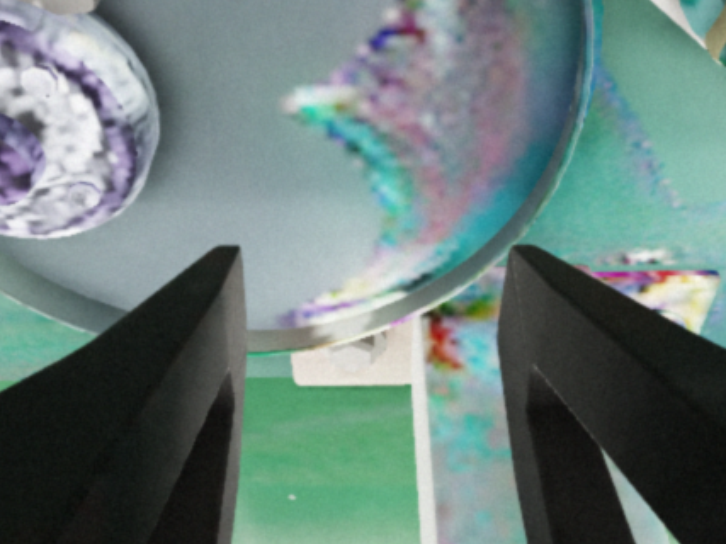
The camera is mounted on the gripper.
Seen from the camera, the point at (283, 291) lies at a depth of 18.6 cm.
The camera depth at the point at (162, 294) is 7.1 cm.
The point at (607, 410) has a depth from the camera of 6.3 cm.
